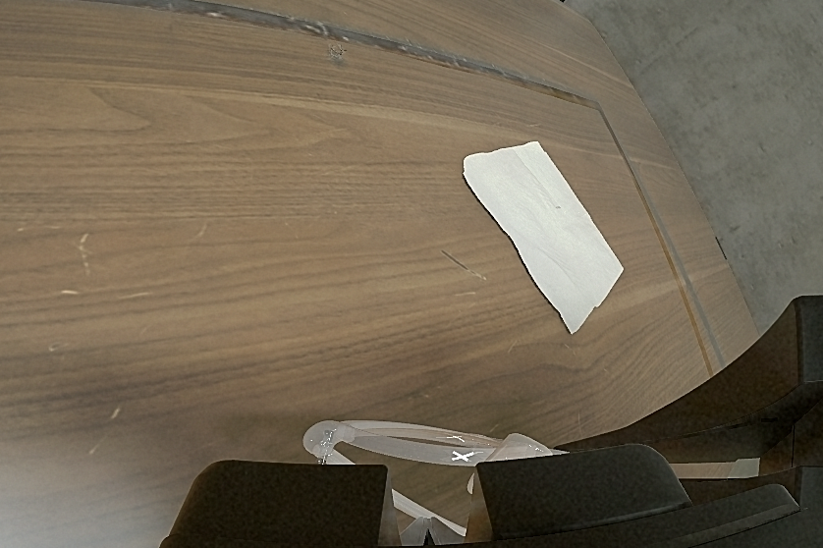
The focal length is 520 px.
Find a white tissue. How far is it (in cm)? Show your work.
Pixel: (574, 279)
Endpoints: (495, 150), (600, 304)
Span in pixels = √((600 − 495)² + (304 − 150)²) = 186 px
True span ≈ 15.6 cm
Distance = focal length × true span / span in pixels = 520 × 15.6 / 186 = 43.6 cm
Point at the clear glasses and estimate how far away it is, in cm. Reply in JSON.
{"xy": [474, 449], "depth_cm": 11.2}
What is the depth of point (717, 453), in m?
0.134
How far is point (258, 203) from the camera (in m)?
0.261
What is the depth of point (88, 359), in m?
0.172
